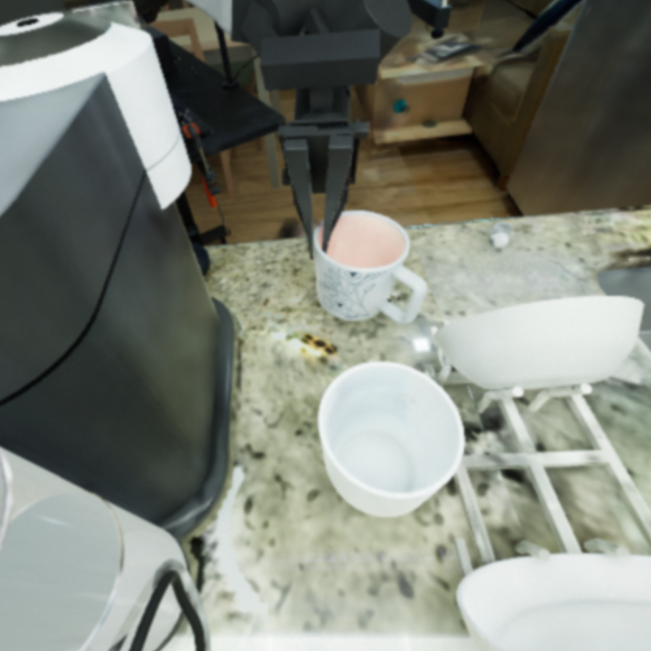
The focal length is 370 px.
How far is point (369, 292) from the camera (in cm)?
38.2
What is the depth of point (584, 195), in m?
1.300
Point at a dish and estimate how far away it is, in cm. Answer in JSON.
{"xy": [511, 338], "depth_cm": 25.8}
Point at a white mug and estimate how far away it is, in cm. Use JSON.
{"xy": [401, 411], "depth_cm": 30.9}
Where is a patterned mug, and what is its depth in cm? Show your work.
Position in the image: (369, 253)
Edges: (369, 212), (369, 317)
Span in the image = 317 - 212 = 105 px
Physical span ≈ 12.0 cm
Depth = focal length · physical span / span in the image = 370 · 12.0 / 105 = 42.3 cm
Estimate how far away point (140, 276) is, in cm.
22.7
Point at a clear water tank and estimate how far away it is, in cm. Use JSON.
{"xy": [53, 561], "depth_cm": 14.2}
